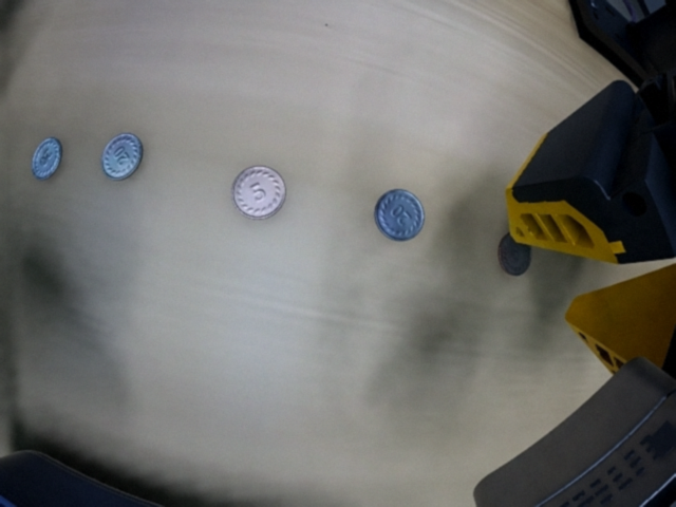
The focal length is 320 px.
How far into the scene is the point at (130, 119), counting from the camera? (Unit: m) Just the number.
0.128
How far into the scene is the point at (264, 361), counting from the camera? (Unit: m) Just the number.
0.134
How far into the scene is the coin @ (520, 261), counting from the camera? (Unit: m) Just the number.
0.154
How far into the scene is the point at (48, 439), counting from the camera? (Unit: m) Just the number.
0.110
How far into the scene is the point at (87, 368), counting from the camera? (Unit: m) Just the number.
0.119
